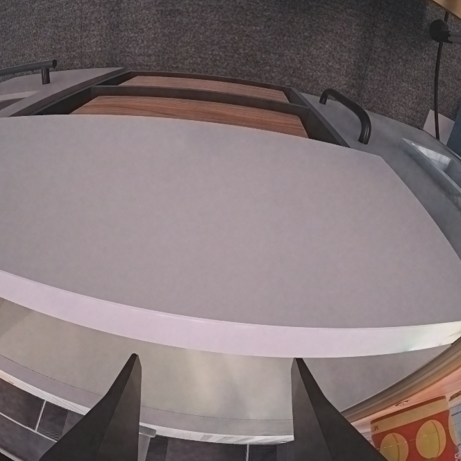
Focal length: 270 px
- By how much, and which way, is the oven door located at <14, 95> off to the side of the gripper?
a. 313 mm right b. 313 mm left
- b
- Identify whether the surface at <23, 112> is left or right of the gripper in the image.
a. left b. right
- a
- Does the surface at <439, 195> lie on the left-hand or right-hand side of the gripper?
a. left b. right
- b
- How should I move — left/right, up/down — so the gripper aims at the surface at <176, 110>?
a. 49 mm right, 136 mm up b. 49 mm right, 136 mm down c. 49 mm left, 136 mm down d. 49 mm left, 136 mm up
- d
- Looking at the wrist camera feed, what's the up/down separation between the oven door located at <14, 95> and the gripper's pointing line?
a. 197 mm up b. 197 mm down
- a
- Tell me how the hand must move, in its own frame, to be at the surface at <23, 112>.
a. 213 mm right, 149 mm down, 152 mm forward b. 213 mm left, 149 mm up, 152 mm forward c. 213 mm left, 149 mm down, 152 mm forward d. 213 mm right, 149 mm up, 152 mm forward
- b
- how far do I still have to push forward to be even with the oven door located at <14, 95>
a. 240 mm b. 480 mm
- a
